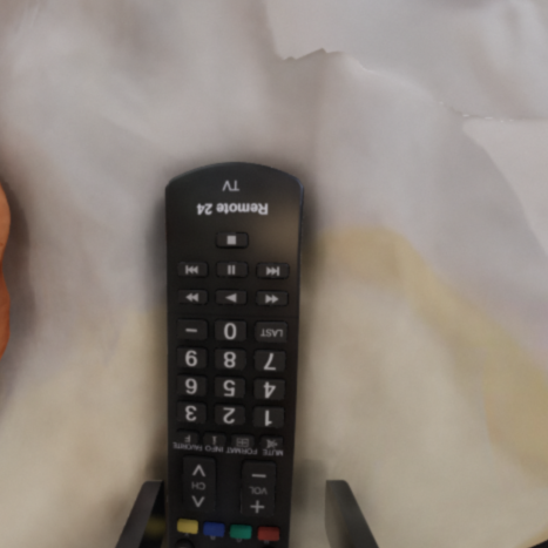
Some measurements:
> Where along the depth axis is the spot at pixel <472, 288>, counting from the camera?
0.131 m
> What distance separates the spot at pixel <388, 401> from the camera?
0.110 m
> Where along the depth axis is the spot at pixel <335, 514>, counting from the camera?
0.088 m
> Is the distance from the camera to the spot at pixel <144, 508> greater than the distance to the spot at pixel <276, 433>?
nope
